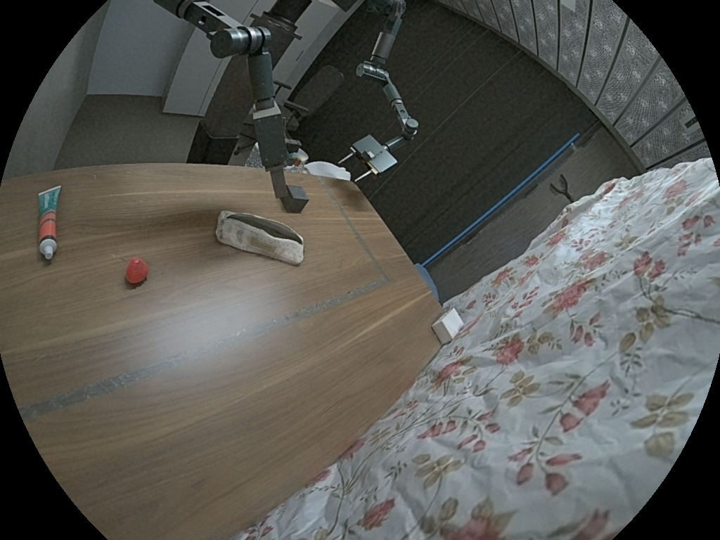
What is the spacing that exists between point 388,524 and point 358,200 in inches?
38.05

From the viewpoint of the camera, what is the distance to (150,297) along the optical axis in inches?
12.26

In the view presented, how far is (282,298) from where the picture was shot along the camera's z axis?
19.42 inches

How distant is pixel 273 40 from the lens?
20.72 inches

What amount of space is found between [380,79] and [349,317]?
94.9 cm

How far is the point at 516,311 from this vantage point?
15.32 inches

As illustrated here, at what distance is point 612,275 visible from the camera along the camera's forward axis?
203 millimetres

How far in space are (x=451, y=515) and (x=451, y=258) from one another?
6.973 feet

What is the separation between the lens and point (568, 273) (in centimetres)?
34.6

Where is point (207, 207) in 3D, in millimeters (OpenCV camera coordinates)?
(-341, -139, 486)

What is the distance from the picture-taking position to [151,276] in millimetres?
329

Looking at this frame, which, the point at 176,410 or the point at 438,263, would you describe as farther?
the point at 438,263

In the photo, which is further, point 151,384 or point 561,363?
point 151,384

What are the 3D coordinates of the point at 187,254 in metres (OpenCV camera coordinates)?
(-0.323, -0.030, 0.400)

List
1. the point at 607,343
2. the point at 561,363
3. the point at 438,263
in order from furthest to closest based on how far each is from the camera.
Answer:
the point at 438,263 > the point at 561,363 > the point at 607,343

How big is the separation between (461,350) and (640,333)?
0.36 m

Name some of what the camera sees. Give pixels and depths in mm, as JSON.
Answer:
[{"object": "pen bag", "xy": [235, 226], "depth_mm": 468}, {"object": "white power socket box", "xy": [441, 328], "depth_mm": 751}, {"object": "gray block", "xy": [294, 198], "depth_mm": 633}]

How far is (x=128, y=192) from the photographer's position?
0.36 meters
